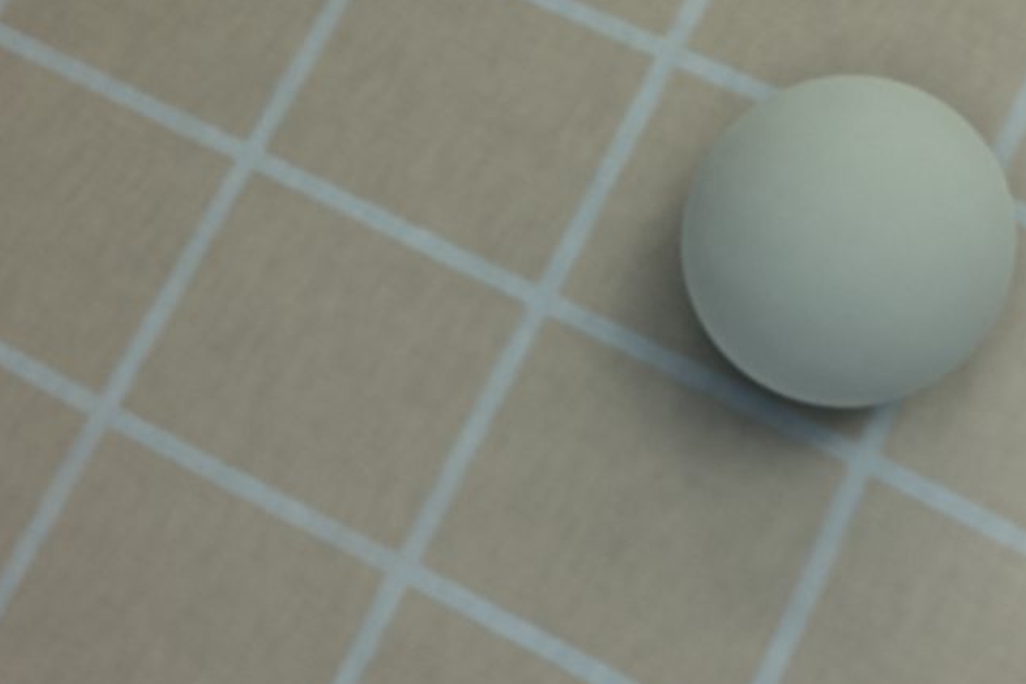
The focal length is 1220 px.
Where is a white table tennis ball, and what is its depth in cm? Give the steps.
Pixel: (868, 201)
Edge pixels: (681, 241), (1016, 241)
Size in the image = 1016 - 681 = 335 px
Real size ≈ 3.8 cm
Distance from the camera = focal length · real size / size in the image = 1220 · 3.8 / 335 = 13.8 cm
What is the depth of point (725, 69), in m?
0.176
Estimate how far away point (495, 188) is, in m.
0.175
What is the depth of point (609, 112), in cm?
17.6
